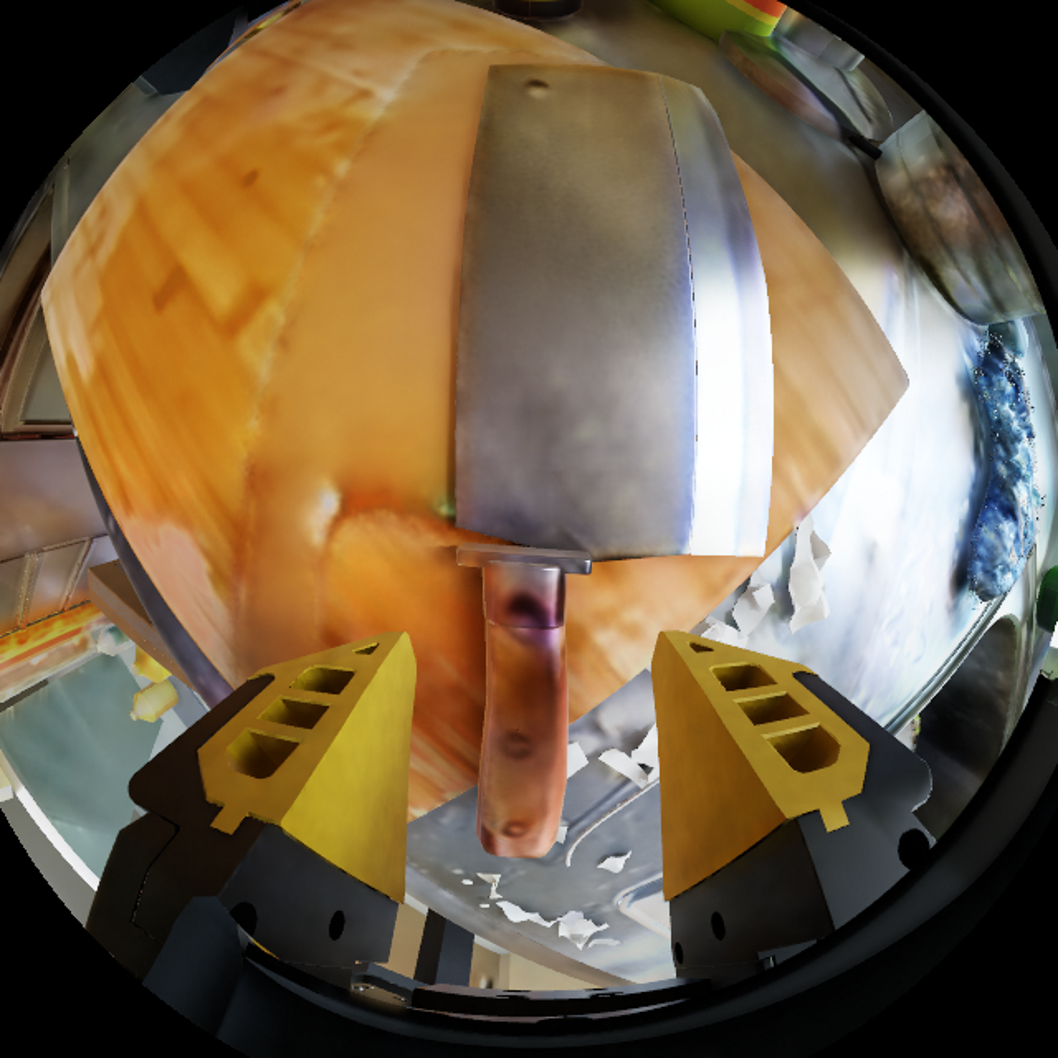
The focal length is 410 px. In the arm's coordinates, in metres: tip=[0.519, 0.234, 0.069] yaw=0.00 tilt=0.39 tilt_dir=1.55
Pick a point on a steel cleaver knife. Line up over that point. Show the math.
Steel cleaver knife: pixel (554, 306)
Going straight down, the gripper lands at: (534, 634)
Error right in the picture ≈ 0.007 m
Error up in the picture ≈ 0.087 m
Picture right, in the arm's axes = (cos(yaw), sin(yaw)) = (cos(0.00), sin(0.00)) = (1.000, 0.000)
Picture up, in the arm's axes = (-sin(yaw), cos(yaw)) = (0.000, 1.000)
Move = error right * picture right + error up * picture up = 0.007 * (1.000, 0.000) + 0.087 * (0.000, 1.000) = (0.007, 0.087) m
Goal = tip + move = (0.519, 0.234) + (0.007, 0.087) = (0.526, 0.321) m
Length of the move = sqrt(0.007^2 + 0.087^2) = 0.087 m
Lined up before moving (within 0.02 m)? 0.087 >= 0.02, so no
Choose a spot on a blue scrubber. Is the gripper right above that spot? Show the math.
Blue scrubber: pixel (989, 566)
Going straight down, the gripper lands at: (534, 634)
Error right in the picture ≈ 0.234 m
Error up in the picture ≈ 0.004 m
Picture right, in the arm's axes = (cos(yaw), sin(yaw)) = (cos(0.00), sin(0.00)) = (1.000, 0.000)
Picture up, in the arm's axes = (-sin(yaw), cos(yaw)) = (0.000, 1.000)
Move = error right * picture right + error up * picture up = 0.234 * (1.000, 0.000) + 0.004 * (0.000, 1.000) = (0.234, 0.004) m
Goal = tip + move = (0.519, 0.234) + (0.234, 0.004) = (0.753, 0.238) m
Length of the move = sqrt(0.234^2 + 0.004^2) = 0.234 m
Lined up (within 0.02 m)? 0.234 >= 0.02, so no
